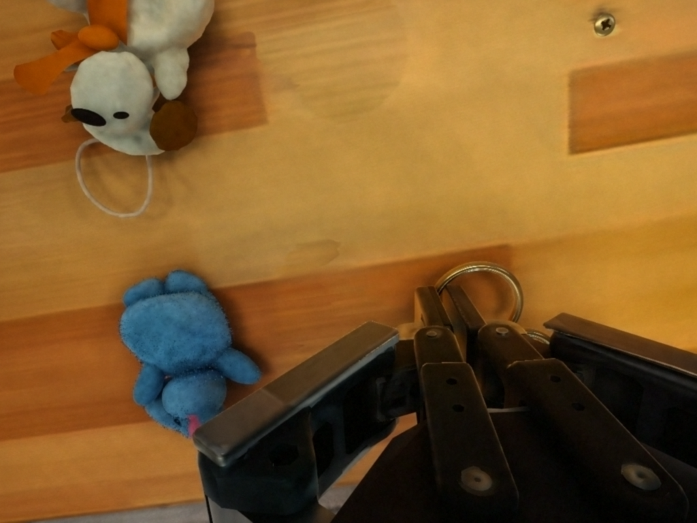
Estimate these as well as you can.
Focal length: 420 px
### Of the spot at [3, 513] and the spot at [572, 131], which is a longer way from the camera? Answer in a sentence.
The more distant is the spot at [3, 513].

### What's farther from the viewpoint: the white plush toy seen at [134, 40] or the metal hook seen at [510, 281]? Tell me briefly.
Looks like the metal hook.

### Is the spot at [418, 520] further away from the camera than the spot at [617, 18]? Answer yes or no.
no

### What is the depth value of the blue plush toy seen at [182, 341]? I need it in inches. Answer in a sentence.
The blue plush toy seen at [182, 341] sits about 6.3 in away.

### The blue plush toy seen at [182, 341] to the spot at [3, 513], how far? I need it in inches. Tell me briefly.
About 6.4 in, straight-line.

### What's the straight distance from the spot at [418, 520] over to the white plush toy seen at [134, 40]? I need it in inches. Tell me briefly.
roughly 5.6 in

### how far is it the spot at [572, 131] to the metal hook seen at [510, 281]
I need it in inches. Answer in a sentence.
I'd say 2.3 in.

